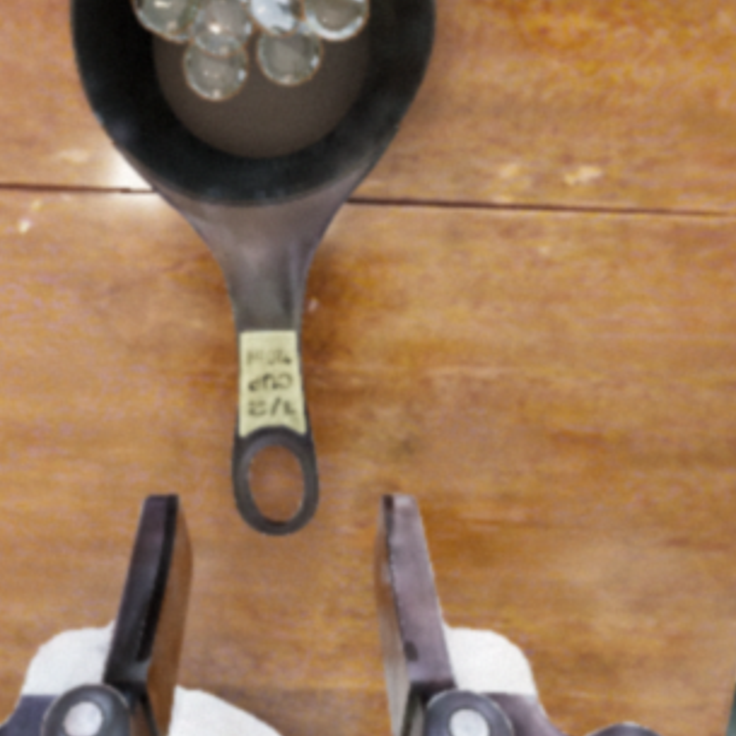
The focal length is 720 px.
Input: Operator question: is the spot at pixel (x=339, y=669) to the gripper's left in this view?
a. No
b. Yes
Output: a
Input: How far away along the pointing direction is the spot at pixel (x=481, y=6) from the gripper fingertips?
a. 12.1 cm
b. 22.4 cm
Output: a
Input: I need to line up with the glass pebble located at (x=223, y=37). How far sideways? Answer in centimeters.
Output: Left by 1.6 cm.
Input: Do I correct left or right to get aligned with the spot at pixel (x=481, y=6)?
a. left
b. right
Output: b
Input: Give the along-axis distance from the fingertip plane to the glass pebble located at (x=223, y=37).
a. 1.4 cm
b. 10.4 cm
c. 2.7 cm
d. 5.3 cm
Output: b
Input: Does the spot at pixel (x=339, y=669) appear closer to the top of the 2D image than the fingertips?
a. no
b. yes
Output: a
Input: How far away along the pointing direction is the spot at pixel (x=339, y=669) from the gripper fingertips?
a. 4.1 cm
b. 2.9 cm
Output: a
